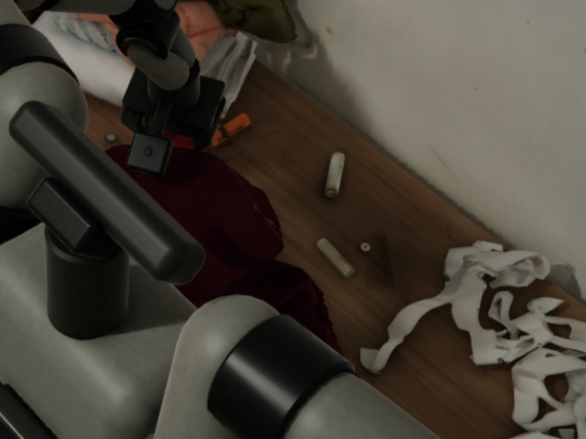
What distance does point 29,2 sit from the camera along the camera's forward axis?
1667 mm

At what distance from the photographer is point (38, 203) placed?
47.93 inches

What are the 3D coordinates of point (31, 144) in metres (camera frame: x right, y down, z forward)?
(-0.182, -0.052, 1.237)

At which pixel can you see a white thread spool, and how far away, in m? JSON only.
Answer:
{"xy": [333, 180], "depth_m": 2.028}

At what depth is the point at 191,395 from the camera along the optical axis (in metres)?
1.203

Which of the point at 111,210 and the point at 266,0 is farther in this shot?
the point at 266,0

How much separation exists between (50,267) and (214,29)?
846mm

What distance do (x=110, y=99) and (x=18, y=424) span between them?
2.494 ft

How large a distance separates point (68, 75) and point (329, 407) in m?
0.370

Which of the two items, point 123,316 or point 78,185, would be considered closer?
point 78,185

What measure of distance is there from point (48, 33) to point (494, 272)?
60.1cm

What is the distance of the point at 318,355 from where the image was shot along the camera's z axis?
1179mm

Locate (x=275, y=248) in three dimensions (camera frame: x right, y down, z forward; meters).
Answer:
(-0.019, 0.032, 1.929)

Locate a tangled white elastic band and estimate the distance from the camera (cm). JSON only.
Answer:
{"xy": [474, 260], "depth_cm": 195.5}

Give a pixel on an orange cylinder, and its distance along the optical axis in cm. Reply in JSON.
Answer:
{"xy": [240, 121], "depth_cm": 207.5}

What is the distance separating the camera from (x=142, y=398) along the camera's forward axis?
1.272 metres

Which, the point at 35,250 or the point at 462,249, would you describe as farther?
the point at 462,249

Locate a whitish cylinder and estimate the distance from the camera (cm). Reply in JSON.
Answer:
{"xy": [335, 260], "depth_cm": 195.7}

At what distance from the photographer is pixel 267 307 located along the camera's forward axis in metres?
1.212

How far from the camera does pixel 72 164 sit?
1219 millimetres

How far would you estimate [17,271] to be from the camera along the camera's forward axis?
133.1 centimetres
